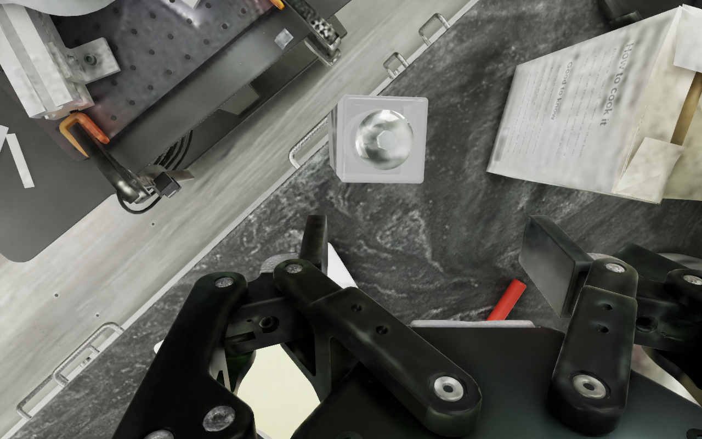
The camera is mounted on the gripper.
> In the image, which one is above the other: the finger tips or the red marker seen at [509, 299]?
the finger tips
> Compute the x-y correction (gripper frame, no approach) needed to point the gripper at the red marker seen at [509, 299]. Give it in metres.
right 0.123 m / down 0.159 m
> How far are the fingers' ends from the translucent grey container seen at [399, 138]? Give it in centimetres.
approximately 5.8 cm
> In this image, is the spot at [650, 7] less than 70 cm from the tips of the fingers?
yes
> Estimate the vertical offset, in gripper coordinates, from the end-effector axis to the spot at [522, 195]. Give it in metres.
down 0.067 m
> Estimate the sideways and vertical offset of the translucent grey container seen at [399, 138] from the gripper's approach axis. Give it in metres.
left 0.004 m / up 0.024 m
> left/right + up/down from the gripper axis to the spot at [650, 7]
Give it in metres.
right 0.232 m / up 0.091 m
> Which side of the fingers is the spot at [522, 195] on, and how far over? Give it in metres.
right 0.135 m
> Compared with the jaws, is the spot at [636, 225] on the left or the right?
right
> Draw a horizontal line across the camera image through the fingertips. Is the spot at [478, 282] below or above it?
below
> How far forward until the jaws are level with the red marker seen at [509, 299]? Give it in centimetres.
approximately 16.6 cm
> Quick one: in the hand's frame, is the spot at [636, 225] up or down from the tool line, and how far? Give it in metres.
down 0.101 m
